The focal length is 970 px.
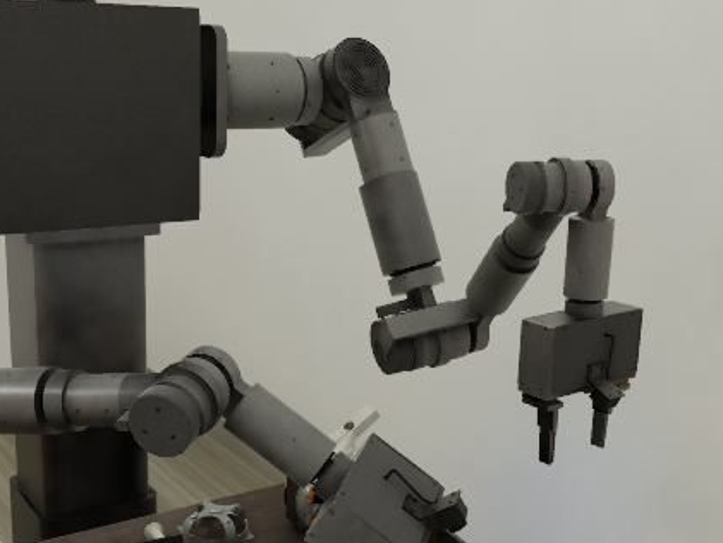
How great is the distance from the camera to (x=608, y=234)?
3.508ft

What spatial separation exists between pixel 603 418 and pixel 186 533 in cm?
50.1

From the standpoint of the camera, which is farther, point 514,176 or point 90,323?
point 90,323

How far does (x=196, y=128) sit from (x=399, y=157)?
276 mm

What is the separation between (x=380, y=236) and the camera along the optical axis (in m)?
1.292

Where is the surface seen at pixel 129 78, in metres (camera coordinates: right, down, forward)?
(-0.270, -0.224, 1.120)

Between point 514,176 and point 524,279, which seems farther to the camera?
point 524,279

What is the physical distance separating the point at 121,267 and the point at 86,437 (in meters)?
0.219

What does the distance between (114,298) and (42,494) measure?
267 millimetres

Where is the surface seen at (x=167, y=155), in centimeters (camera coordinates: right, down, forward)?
(-23.5, -14.0, 116.7)

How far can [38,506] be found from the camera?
1204 mm

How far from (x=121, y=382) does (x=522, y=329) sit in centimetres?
47.5

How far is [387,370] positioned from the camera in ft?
4.189

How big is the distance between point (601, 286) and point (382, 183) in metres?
0.339

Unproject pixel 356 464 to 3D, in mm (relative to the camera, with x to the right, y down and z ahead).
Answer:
(-4, 163, 812)

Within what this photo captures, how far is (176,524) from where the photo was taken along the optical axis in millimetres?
1045

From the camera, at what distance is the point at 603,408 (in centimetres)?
108.6

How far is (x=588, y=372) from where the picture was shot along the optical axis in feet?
3.590

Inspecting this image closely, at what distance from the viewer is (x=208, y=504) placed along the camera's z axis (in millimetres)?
1040

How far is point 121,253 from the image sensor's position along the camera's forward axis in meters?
1.167
